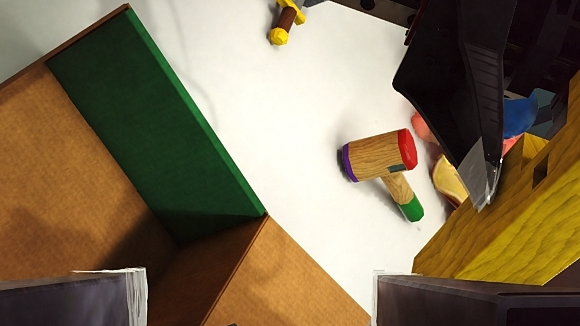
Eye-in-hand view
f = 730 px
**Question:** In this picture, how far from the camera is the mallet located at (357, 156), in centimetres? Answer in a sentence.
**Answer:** Looking through the camera, the mallet located at (357, 156) is about 75.3 cm away.

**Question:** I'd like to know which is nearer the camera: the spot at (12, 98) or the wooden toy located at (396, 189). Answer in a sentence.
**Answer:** Comparing the spot at (12, 98) and the wooden toy located at (396, 189), the smaller distance from the camera belongs to the spot at (12, 98).

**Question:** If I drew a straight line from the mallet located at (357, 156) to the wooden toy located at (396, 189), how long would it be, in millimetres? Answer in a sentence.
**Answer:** The segment joining the mallet located at (357, 156) and the wooden toy located at (396, 189) has a length of 75 mm.

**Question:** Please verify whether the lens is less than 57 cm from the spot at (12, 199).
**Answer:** Yes

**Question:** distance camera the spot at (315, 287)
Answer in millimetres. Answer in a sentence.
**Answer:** From the viewpoint of this photo, the spot at (315, 287) is 477 mm away.

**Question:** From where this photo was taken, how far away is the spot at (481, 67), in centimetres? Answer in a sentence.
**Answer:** Relative to the camera, the spot at (481, 67) sits at a depth of 25.9 cm.

